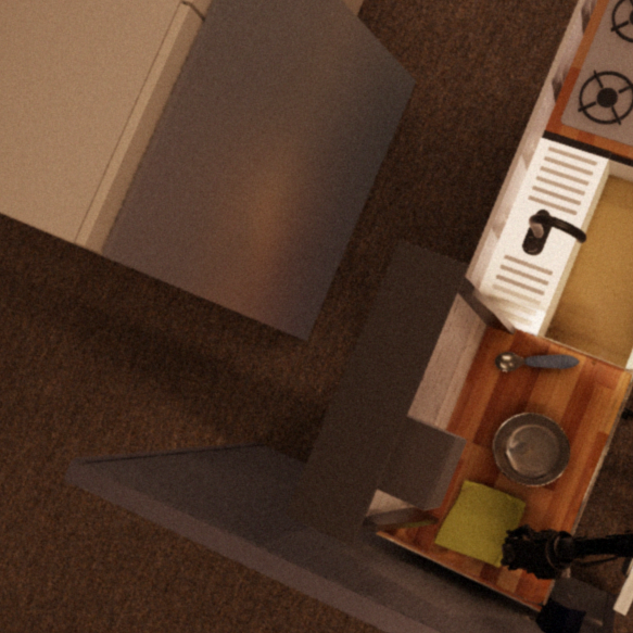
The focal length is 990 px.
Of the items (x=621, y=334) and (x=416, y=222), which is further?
(x=416, y=222)

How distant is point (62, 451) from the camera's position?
2.421m

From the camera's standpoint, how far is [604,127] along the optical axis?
5.337 feet

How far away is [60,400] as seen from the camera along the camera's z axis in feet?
8.015

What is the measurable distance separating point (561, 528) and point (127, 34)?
109.0 cm

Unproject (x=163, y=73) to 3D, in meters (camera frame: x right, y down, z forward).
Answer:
(-0.259, -0.412, 1.682)

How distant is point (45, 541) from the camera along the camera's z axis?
2398 mm

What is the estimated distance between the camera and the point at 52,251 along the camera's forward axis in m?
2.512

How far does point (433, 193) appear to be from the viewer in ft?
7.378

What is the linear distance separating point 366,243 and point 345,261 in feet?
0.204

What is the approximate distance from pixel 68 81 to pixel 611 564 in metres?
1.409

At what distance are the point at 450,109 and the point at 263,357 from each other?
71.9 centimetres

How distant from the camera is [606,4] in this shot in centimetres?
166.1

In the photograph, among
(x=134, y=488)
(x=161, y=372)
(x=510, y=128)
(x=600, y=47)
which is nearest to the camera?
(x=134, y=488)

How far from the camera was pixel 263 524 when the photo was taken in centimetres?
156.7

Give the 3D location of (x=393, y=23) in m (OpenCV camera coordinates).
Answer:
(0.183, -0.698, 2.339)

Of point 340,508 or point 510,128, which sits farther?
point 510,128
